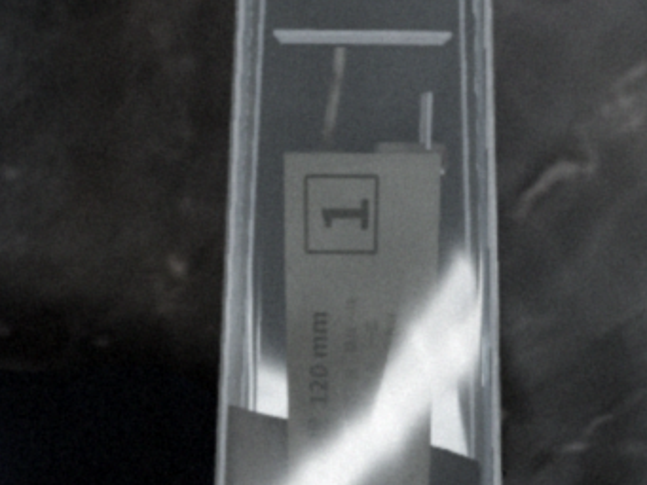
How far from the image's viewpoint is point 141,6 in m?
0.08

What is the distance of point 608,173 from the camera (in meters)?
0.08

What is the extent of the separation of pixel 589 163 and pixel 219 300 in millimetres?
63

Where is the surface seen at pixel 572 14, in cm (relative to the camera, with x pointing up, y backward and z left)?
(3.5, -7.3, -3.8)

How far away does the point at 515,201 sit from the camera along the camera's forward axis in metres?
0.08

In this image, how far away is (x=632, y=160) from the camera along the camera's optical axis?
0.08 meters

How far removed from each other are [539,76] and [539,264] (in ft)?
0.10

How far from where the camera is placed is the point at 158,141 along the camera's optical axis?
0.267 feet

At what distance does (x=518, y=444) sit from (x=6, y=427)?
8.0 cm

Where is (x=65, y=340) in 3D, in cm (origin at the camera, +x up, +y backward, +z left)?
(-1.5, -9.0, 4.2)

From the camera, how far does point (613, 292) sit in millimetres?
83

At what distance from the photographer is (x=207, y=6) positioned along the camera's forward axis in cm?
7.6

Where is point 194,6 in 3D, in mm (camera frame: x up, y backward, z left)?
(36, -76, 19)

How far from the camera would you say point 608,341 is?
85 millimetres

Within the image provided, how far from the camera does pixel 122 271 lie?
3.42 inches
